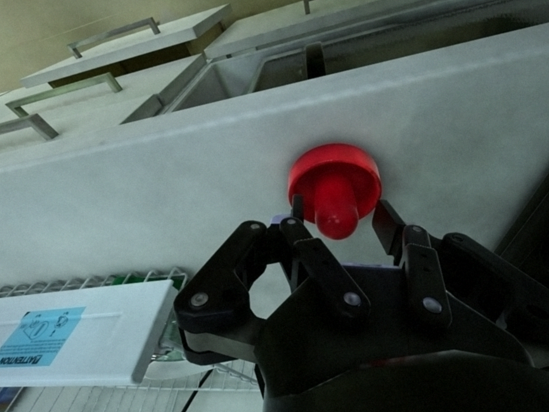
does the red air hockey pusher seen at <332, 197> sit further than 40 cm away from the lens No
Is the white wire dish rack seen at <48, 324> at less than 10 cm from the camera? No
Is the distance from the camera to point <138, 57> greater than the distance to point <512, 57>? Yes
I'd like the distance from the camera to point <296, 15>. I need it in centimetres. 52.6
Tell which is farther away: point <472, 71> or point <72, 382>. point <72, 382>
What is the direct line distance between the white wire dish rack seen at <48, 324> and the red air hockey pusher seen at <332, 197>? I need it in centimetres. 36.3
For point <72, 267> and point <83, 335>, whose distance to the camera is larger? point <72, 267>
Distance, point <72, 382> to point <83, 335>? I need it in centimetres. 4.5
